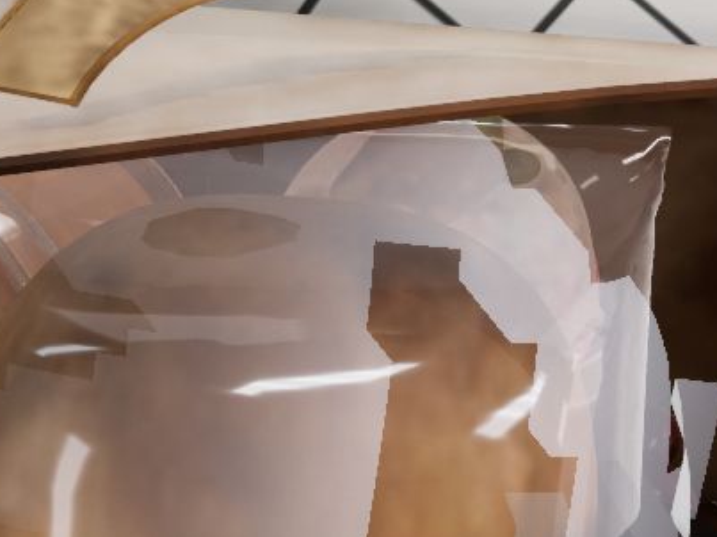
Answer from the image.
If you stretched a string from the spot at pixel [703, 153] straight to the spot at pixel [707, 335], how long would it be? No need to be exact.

5 cm

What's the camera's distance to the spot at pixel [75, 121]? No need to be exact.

9 cm

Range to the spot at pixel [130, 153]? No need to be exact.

7 cm

